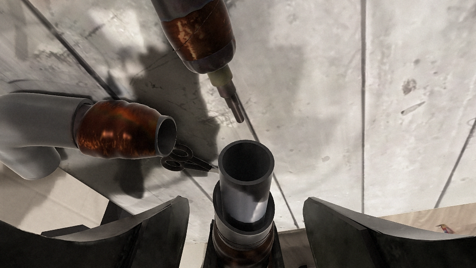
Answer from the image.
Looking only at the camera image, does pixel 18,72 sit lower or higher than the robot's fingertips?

Higher.

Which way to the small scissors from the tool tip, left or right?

Left.

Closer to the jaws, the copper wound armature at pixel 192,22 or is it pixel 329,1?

The copper wound armature.

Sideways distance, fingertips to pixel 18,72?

15.7 cm left.

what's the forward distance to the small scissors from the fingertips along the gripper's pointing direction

9.9 cm.

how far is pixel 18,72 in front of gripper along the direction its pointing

8.3 cm.

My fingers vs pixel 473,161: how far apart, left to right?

24.3 cm right.

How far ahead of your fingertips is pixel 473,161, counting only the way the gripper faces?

11.1 cm.

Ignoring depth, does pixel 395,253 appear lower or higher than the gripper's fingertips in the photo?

Lower.

